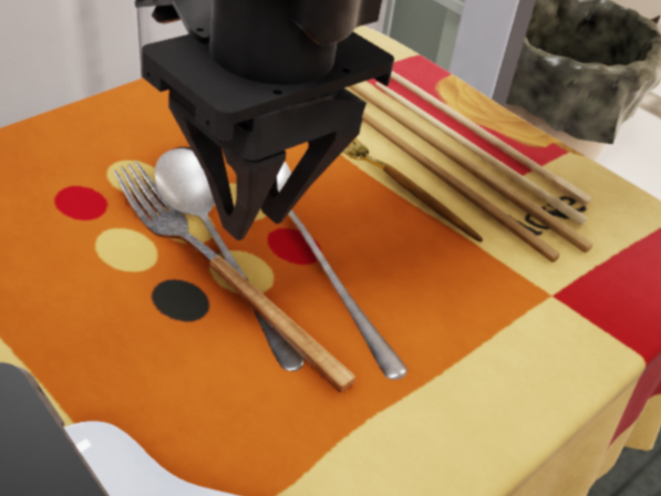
What is the distance between the camera and the silver spoon at (375, 342)? Roughly is fine. Its depth is about 45 cm.
depth check: the spot at (617, 422) vs the fork at (342, 379), which is farther The spot at (617, 422) is further.
Quick one: depth of the pale chopstick at (518, 177)? Roughly is fine. 58 cm or so.
